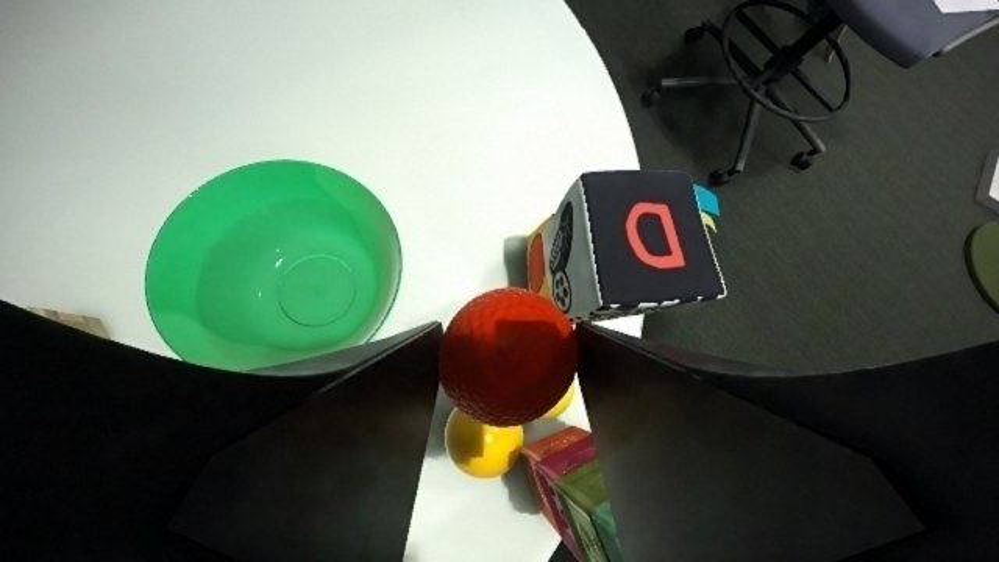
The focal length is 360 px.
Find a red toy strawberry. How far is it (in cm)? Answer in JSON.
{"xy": [515, 355], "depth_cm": 9.1}
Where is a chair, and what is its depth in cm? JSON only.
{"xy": [903, 32], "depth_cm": 85.2}
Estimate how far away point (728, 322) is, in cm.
123.2
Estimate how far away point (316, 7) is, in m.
0.387
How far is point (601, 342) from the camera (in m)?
0.088
